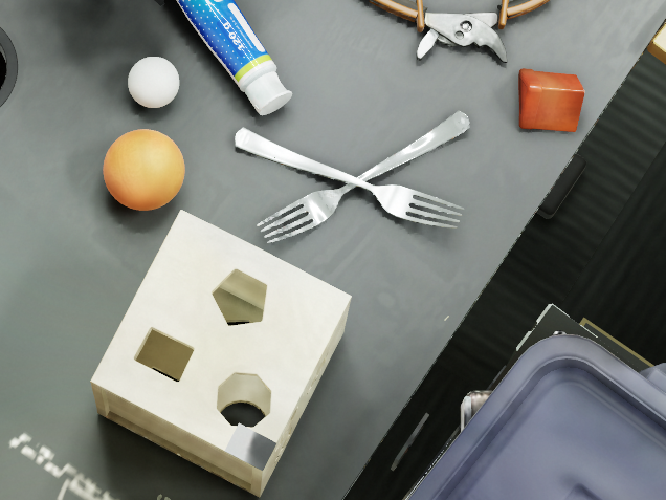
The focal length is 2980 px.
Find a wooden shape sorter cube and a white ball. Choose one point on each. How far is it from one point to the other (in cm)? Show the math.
Wooden shape sorter cube: at (179, 311), depth ~ 214.9 cm
White ball: at (158, 90), depth ~ 229.8 cm
Offset across the image ~ 16.0 cm
Depth offset = 229.8 - 214.9 = 14.9 cm
Straight-line distance = sqrt(offset across the image**2 + depth offset**2) = sqrt(16.0**2 + 14.9**2) = 21.9 cm
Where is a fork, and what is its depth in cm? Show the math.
Pixel: (394, 205)
Edge pixels: (234, 140), (457, 222)
Size in the image = sqrt((457 - 234)**2 + (222 - 140)**2) = 238 px
Physical size ~ 18.4 cm
Distance from the camera = focal length * physical size / size in the image = 2980 * 18.4 / 238 = 230.4 cm
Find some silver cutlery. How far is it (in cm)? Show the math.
Pixel: (450, 128)
Edge pixels: (376, 177), (467, 117)
Size in the image = sqrt((467 - 376)**2 + (177 - 117)**2) = 109 px
Physical size ~ 8.5 cm
Distance from the camera = focal length * physical size / size in the image = 2980 * 8.5 / 109 = 232.4 cm
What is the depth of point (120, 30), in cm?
234.9
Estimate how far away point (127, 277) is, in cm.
229.9
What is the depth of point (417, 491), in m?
2.126
